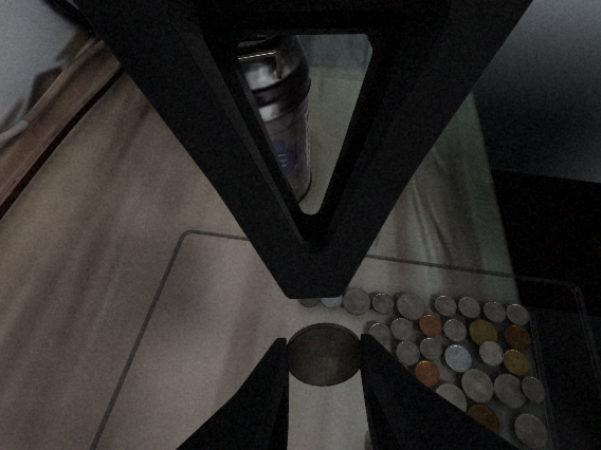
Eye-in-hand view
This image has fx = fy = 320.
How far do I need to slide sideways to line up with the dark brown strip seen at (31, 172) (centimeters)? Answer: left 28 centimeters
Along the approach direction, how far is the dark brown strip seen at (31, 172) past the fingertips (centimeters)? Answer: about 25 centimeters
